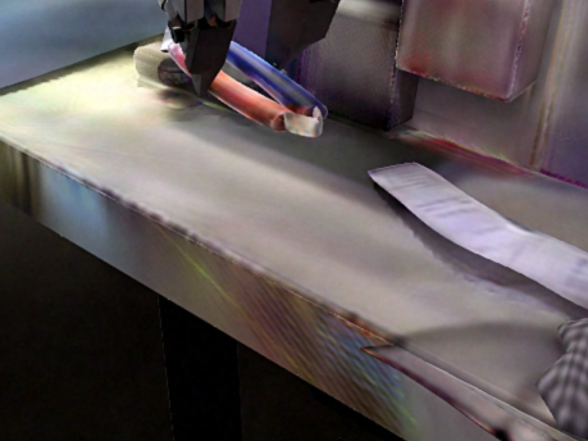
What's the camera's distance to the thread snips at (292, 113) in centimetres?
Answer: About 29.7 centimetres
Can you estimate how far the blue-grey rectangular sheet at (57, 5) is from point (167, 80) in centimetres?
Answer: About 20.5 centimetres
From where this photo was taken, how far away is point (415, 96) in centimetres?
Answer: About 43.7 centimetres
How far does the pale lavender strip at (564, 259) lie from the point of view of this shot in centimetres?
Answer: About 32.0 centimetres
What distance is there between point (557, 328) and the pale lavender strip at (564, 259) in centimetres?
Answer: About 3.6 centimetres
distance from camera to point (450, 63) in centimetres?
Answer: About 39.2 centimetres
What's the distance from my viewpoint to the blue-grey rectangular sheet at (57, 5) in centimetres?
Answer: About 62.4 centimetres
